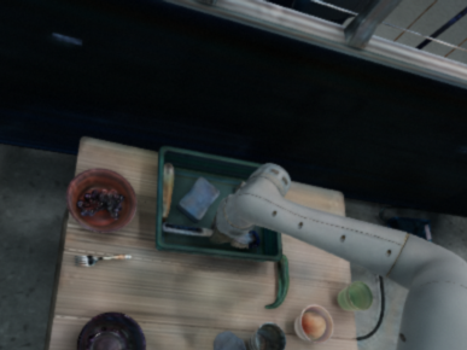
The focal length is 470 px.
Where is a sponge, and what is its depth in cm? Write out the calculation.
Pixel: (196, 196)
Endpoints: (188, 191), (208, 208)
Span in the image = √((208 - 188)² + (208 - 191)²) = 26 px
Physical span ≈ 6.7 cm
Depth = focal length · physical span / span in the image = 470 · 6.7 / 26 = 121.1 cm
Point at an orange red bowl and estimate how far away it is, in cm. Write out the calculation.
Pixel: (88, 179)
Endpoints: (66, 200), (136, 200)
Span in the image = 136 - 66 = 70 px
Physical span ≈ 15.8 cm
Depth = focal length · physical span / span in the image = 470 · 15.8 / 70 = 106.1 cm
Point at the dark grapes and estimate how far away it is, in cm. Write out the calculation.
Pixel: (94, 204)
Endpoints: (77, 200), (121, 205)
Span in the image = √((121 - 77)² + (205 - 200)²) = 44 px
Physical span ≈ 10.0 cm
Depth = focal length · physical span / span in the image = 470 · 10.0 / 44 = 106.8 cm
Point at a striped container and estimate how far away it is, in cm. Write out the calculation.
Pixel: (268, 334)
Endpoints: (252, 335), (285, 343)
Span in the image = √((285 - 252)² + (343 - 335)²) = 34 px
Physical span ≈ 8.4 cm
Depth = focal length · physical span / span in the image = 470 · 8.4 / 34 = 116.1 cm
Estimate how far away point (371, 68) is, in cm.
125.5
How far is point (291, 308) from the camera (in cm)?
122.8
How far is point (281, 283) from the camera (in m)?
1.216
